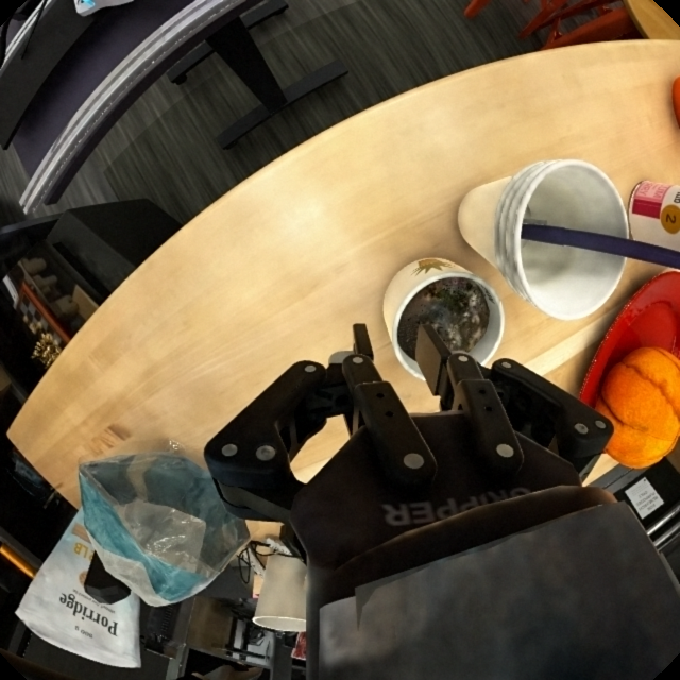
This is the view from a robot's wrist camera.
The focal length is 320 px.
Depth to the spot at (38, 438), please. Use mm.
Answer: approx. 335 mm
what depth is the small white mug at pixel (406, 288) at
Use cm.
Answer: approx. 19.9 cm
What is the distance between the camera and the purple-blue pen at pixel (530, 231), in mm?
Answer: approx. 161 mm
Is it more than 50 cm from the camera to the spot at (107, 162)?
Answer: yes
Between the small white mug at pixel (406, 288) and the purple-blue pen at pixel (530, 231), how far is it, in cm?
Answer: approx. 8.8 cm
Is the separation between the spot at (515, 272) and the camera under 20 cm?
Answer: yes
